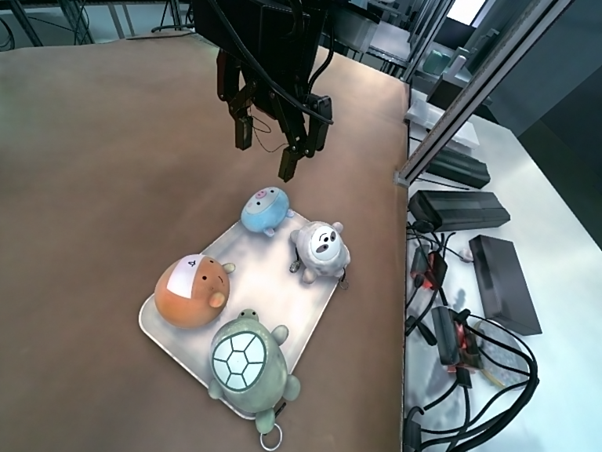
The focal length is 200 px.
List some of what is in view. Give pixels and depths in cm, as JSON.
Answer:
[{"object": "grey plush toy", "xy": [315, 237], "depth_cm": 33.3}, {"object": "dark grey box", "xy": [510, 285], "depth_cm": 45.7}, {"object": "power supply", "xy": [478, 209], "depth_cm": 59.3}, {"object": "round plush toy", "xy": [176, 290], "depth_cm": 23.2}, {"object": "light blue plush toy", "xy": [271, 205], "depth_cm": 36.7}, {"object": "turtle plush toy", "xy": [242, 340], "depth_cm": 22.6}]

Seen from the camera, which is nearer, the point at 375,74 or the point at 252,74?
the point at 252,74

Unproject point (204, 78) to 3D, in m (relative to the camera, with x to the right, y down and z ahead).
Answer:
(-0.352, -0.537, 0.732)

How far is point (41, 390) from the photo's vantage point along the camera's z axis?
222mm

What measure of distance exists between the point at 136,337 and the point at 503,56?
77.8 cm

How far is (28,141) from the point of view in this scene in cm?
40.2

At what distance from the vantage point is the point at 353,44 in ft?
0.702

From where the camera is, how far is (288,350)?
0.971 ft

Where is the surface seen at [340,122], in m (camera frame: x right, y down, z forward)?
(0.154, -0.402, 0.785)

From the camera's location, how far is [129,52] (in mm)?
712

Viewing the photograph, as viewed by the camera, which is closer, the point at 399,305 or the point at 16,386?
the point at 16,386

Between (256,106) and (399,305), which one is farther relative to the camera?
(399,305)

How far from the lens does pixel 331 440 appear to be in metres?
0.254

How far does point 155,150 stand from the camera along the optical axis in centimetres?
46.9

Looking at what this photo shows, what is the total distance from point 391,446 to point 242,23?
0.474 m

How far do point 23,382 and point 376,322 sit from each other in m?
0.459

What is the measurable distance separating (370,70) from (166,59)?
1.223 meters

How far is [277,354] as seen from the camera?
23.8cm
